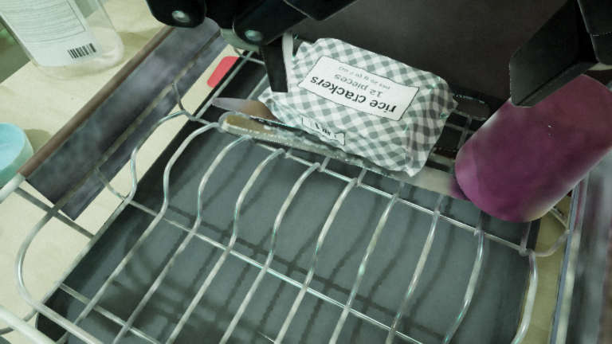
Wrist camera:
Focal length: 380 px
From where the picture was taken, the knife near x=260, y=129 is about 31.8 centimeters away.
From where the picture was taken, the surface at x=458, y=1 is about 26.9 centimeters away.
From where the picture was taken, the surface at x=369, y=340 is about 26.9 centimeters away.
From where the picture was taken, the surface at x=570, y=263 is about 22.1 centimeters away.
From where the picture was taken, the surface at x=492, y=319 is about 27.1 centimeters away.
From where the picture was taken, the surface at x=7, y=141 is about 39.3 centimeters away.
